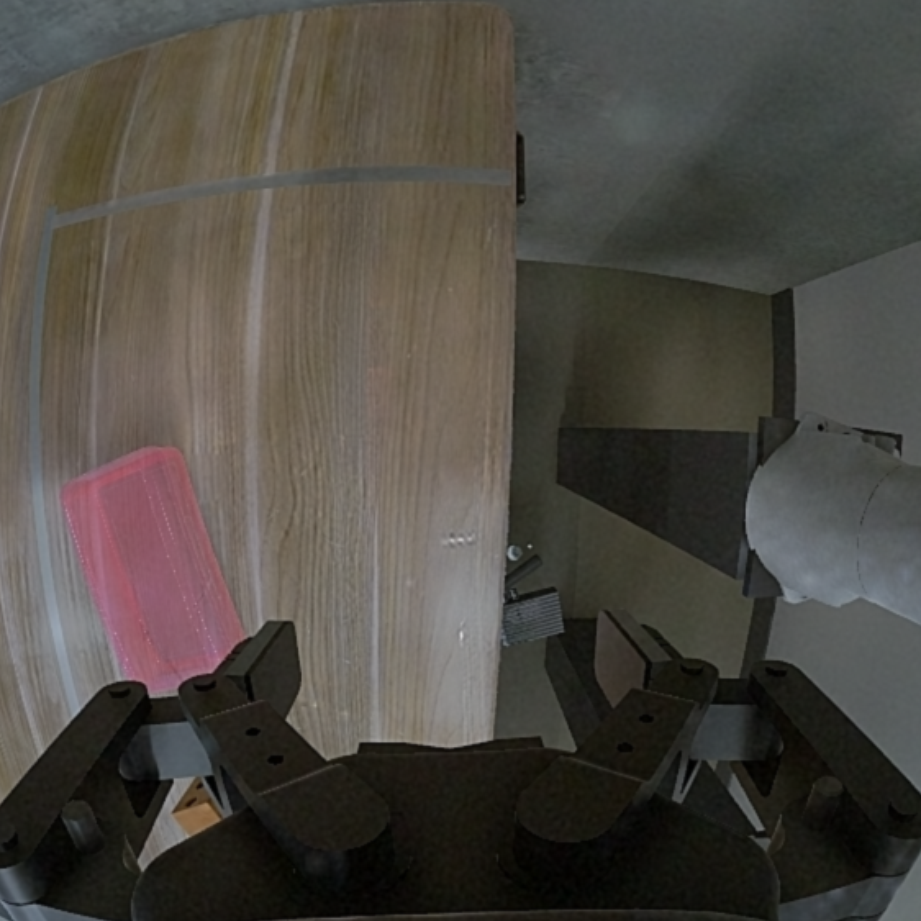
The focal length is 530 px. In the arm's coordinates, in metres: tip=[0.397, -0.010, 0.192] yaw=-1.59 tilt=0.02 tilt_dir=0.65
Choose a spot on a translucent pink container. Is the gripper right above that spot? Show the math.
Translucent pink container: at (133, 584)
Going straight down, the gripper lands at: (446, 502)
Gap right in the picture ≈ -0.265 m
Gap up in the picture ≈ -0.053 m
Picture right, in the arm's axes = (cos(yaw), sin(yaw)) = (cos(-1.59), sin(-1.59)) = (-0.019, -1.000)
Picture up, in the arm's axes = (-sin(yaw), cos(yaw)) = (1.000, -0.019)
Move = gap right × picture right + gap up × picture up = -0.265 × (-0.019, -1.000) + (-0.053) × (1.000, -0.019) = (-0.048, 0.266) m
New position = tip + move = (0.397, -0.010) + (-0.048, 0.266) = (0.349, 0.256) m
Length of the move = √((-0.048)² + 0.266²) = 0.270 m
Lined up (within 0.02 m)? 0.270 ≥ 0.02, so no
